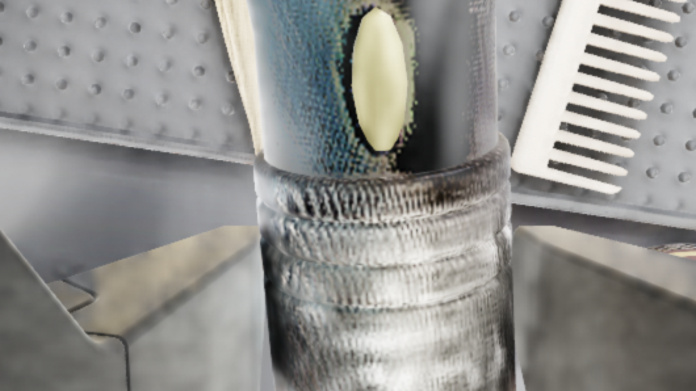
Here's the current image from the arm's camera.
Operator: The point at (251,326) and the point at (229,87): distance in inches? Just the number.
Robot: 6.2
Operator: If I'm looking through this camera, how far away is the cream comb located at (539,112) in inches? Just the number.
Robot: 9.5
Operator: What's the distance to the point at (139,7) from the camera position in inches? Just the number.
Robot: 9.4
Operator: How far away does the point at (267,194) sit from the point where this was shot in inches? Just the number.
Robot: 3.7
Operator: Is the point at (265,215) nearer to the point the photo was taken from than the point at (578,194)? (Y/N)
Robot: Y
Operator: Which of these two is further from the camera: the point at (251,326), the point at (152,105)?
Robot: point at (152,105)
